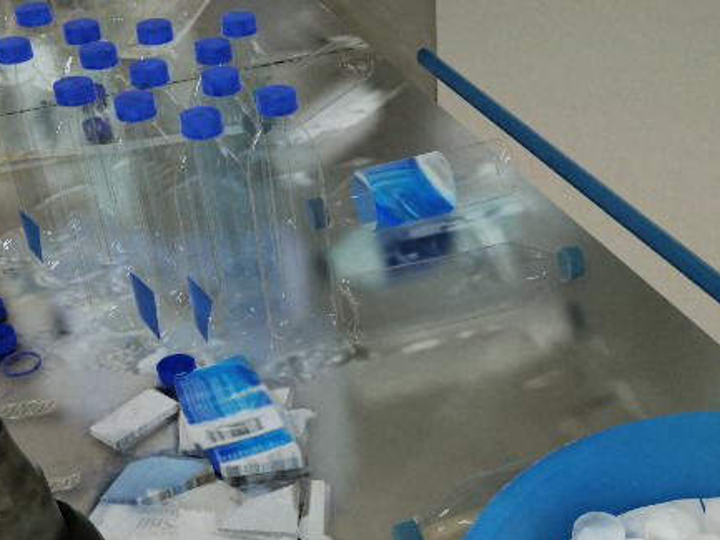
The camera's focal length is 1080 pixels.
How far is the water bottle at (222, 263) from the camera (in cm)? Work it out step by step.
True size ≈ 19.7 cm
Endpoints: (200, 106), (237, 365)
Apparent size = √((237 − 200)² + (365 − 106)²) = 262 px
Depth = focal length × true size ÷ apparent size = 1080 × 19.7 ÷ 262 = 81.2 cm
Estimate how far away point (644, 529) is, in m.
0.63
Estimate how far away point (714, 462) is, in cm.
63.9
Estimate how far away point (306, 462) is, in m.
0.75
